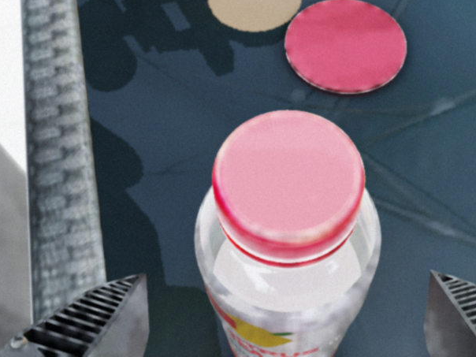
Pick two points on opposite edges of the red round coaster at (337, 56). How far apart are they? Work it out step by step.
Actual size ≈ 8.7 cm
Opposite edges: (285, 46), (406, 46)
Size in the image = 406 − 285 = 121 px
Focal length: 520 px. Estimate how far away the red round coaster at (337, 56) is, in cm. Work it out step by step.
Depth = focal length × actual size / size in the image = 520 × 8.7 / 121 = 37.4 cm
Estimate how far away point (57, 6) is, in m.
0.39
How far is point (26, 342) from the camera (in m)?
0.14
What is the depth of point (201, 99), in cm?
35.7
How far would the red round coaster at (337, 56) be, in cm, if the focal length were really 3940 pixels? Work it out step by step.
Depth = focal length × actual size / size in the image = 3940 × 8.7 / 121 = 283.3 cm
